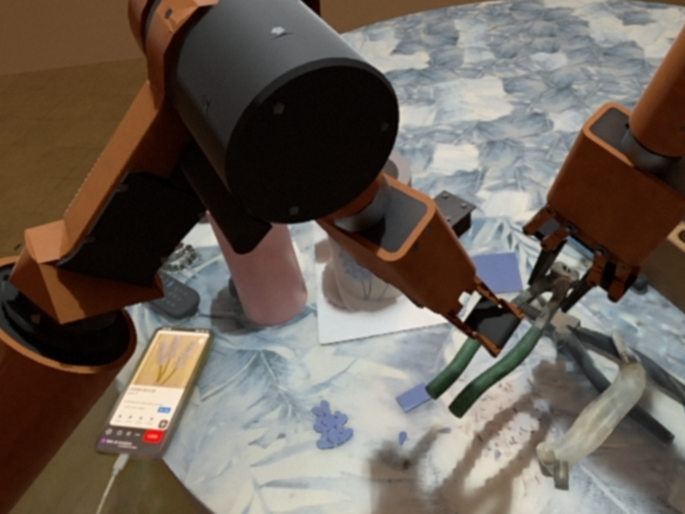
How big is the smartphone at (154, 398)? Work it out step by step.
Physical span ≈ 17.6 cm
Endpoints: (114, 475), (193, 327)
Apparent span = sqrt((193 - 114)^2 + (475 - 327)^2) = 168 px
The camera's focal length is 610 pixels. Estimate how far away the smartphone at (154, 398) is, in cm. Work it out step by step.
Depth = focal length * physical span / apparent span = 610 * 17.6 / 168 = 63.9 cm
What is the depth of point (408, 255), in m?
0.306
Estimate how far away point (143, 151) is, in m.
0.191
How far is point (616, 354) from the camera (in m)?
0.619
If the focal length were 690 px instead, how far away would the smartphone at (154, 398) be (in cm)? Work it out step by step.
Depth = focal length * physical span / apparent span = 690 * 17.6 / 168 = 72.3 cm
